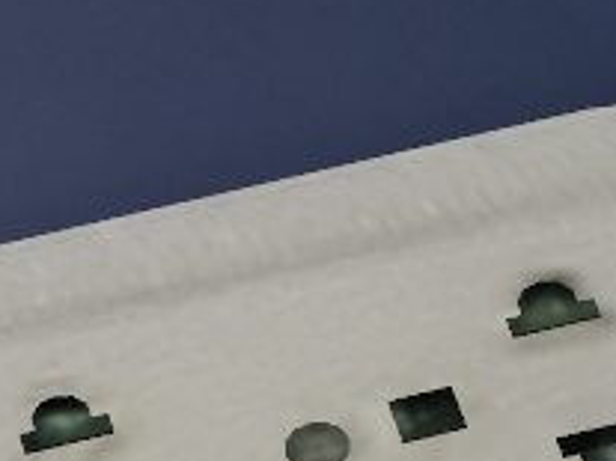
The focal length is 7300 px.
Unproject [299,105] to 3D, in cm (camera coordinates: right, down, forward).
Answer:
(-0.1, -1.1, 62.6)

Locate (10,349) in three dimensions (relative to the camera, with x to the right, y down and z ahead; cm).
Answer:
(-2.4, 0.9, 57.9)

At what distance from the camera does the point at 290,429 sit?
57.0cm

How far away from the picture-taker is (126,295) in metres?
0.582

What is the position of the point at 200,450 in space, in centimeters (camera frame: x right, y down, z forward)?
(-0.8, 1.7, 57.0)

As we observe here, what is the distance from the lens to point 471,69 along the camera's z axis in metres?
0.628

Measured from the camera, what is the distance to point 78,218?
61.8cm

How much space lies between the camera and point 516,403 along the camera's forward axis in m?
0.571

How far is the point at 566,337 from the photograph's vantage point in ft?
1.887

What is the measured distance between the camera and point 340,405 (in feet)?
1.876

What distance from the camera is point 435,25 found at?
0.632 m

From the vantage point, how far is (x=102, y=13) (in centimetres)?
63.6
